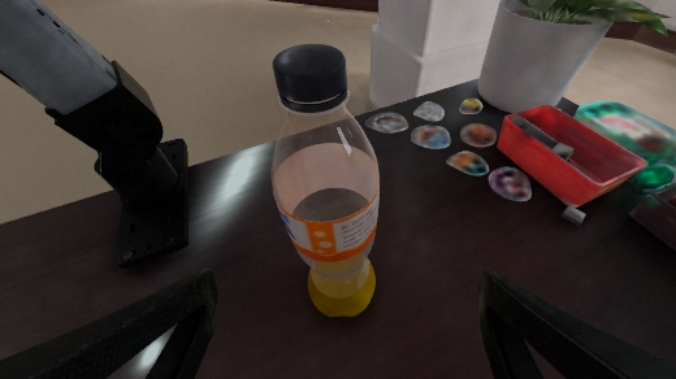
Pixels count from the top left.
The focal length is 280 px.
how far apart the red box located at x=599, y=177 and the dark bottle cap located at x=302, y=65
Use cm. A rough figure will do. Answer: Close to 44 centimeters.
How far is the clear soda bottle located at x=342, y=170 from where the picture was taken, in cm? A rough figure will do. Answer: Maybe 13 centimeters.
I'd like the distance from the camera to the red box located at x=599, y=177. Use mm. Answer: 345 millimeters or so.
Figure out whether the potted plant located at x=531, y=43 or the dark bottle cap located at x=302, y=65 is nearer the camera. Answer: Closer: the dark bottle cap
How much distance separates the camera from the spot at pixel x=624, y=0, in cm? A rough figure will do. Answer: Roughly 32 centimeters.
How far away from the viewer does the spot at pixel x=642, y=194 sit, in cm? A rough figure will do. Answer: 31 centimeters, roughly.
